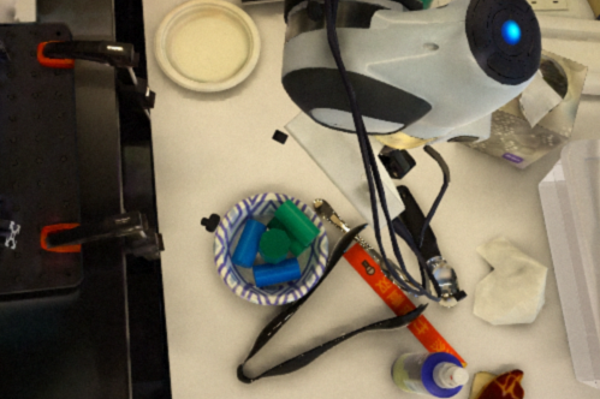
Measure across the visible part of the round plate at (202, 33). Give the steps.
Actual span ≈ 15.3 cm
Opposite edges: (153, 44), (260, 44)
Apparent span = 260 - 153 = 107 px
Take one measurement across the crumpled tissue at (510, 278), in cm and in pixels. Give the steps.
Actual span ≈ 11.0 cm
Opposite edges: (509, 324), (512, 245)
Apparent span = √((512 - 509)² + (324 - 245)²) = 79 px
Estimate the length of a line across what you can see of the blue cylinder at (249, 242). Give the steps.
Actual span ≈ 6.3 cm
Opposite edges: (240, 265), (258, 221)
Apparent span = √((258 - 240)² + (265 - 221)²) = 48 px
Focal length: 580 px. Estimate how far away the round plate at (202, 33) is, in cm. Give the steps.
Depth = focal length × actual span / apparent span = 580 × 15.3 / 107 = 82.9 cm
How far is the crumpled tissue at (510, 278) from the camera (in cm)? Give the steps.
Depth = focal length × actual span / apparent span = 580 × 11.0 / 79 = 80.8 cm
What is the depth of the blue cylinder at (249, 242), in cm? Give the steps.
Depth = focal length × actual span / apparent span = 580 × 6.3 / 48 = 76.1 cm
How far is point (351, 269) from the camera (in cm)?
80.1
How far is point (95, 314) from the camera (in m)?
0.611
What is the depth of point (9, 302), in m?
0.604
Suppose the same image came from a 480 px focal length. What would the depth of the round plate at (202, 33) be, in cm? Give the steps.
Depth = focal length × actual span / apparent span = 480 × 15.3 / 107 = 68.6 cm
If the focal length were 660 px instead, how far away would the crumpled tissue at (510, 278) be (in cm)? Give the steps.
Depth = focal length × actual span / apparent span = 660 × 11.0 / 79 = 91.9 cm
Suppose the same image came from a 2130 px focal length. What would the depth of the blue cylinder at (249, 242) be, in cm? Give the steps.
Depth = focal length × actual span / apparent span = 2130 × 6.3 / 48 = 279.6 cm
